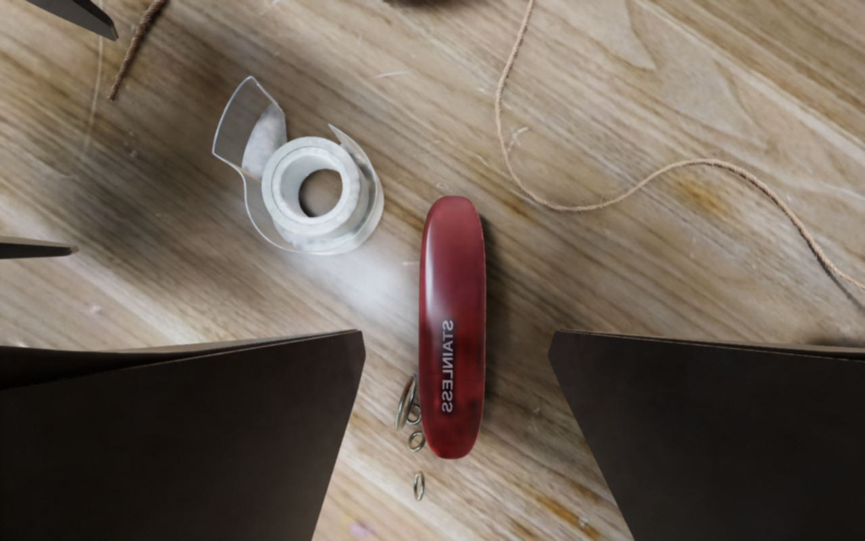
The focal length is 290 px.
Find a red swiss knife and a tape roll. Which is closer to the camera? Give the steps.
Red swiss knife: pixel (448, 276), depth ≈ 12.0 cm
Tape roll: pixel (242, 138), depth ≈ 14.5 cm
Compare the depths: 12.0 < 14.5
Answer: red swiss knife
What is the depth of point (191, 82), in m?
0.150
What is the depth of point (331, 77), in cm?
15.0
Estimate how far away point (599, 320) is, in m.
0.151
